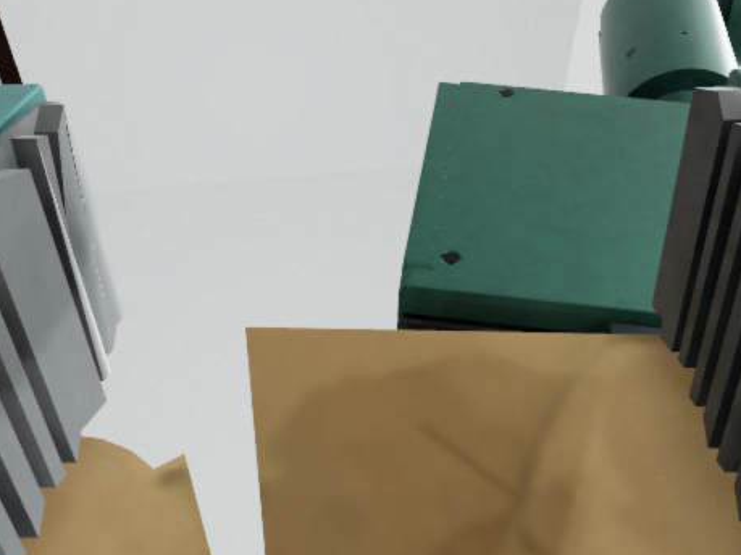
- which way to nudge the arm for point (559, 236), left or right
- right
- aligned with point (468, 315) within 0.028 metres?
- no
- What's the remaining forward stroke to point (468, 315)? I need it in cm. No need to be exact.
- 7 centimetres
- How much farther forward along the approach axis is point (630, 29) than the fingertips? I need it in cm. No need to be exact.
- 21 centimetres
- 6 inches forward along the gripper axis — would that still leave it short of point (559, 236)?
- no
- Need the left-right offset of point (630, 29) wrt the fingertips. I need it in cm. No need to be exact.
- right: 8 centimetres
